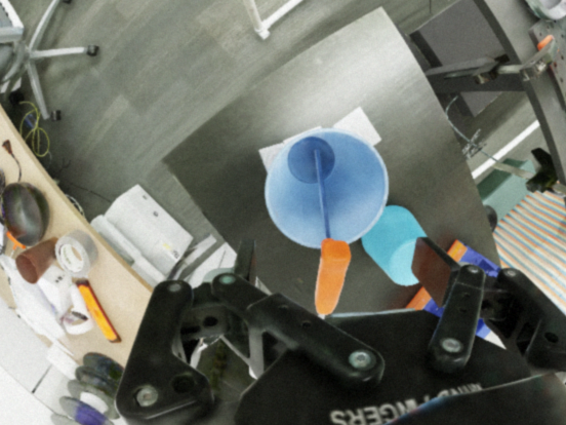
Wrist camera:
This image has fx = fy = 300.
left or right from the jaws to the surface at <259, 127>: left
left or right from the jaws to the surface at <288, 102>: left
left or right from the jaws to the surface at <391, 148>: right
gripper-frame vertical shift to the surface at <391, 148> (millimetres; positive means up): +32
